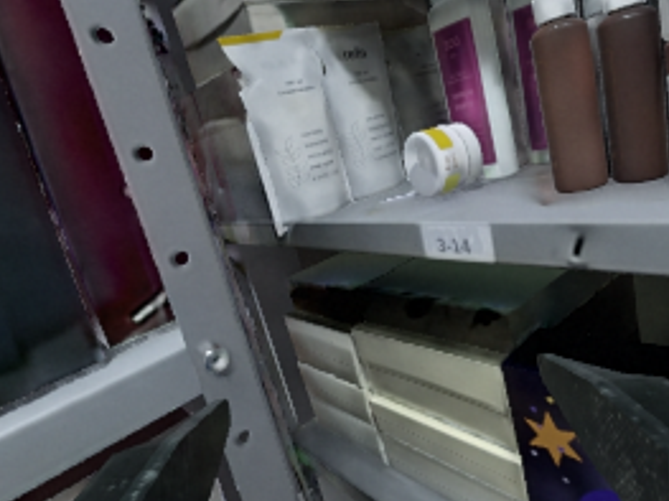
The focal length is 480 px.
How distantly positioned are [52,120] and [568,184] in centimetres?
30.7

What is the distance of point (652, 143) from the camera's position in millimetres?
288

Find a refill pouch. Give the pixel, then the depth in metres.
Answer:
(303, 156), 0.482 metres

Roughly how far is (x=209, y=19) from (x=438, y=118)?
0.29m

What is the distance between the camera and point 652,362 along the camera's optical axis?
33.2cm

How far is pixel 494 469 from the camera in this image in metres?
0.47

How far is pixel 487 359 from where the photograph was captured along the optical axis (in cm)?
42.9

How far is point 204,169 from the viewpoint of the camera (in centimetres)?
64.5

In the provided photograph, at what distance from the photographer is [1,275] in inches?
8.44

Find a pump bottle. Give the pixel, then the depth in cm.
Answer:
(563, 105), 30.1 cm

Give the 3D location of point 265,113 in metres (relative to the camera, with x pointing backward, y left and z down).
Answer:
(-0.472, 0.060, -0.139)

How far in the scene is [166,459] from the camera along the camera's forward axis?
9.2 centimetres

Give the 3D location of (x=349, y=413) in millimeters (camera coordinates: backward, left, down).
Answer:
(-667, -33, 223)

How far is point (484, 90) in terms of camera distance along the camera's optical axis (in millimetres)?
422
